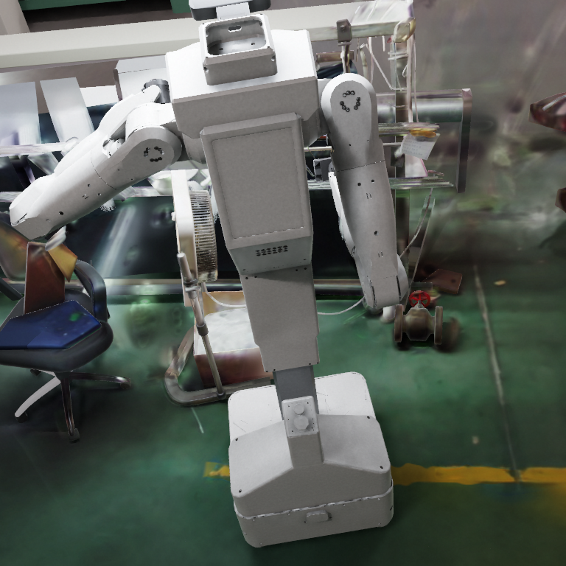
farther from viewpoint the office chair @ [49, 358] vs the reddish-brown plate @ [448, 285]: the reddish-brown plate
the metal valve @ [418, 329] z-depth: 8.5 ft
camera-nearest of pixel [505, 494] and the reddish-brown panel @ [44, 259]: pixel [505, 494]
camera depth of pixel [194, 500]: 7.4 ft
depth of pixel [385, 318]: 9.2 ft
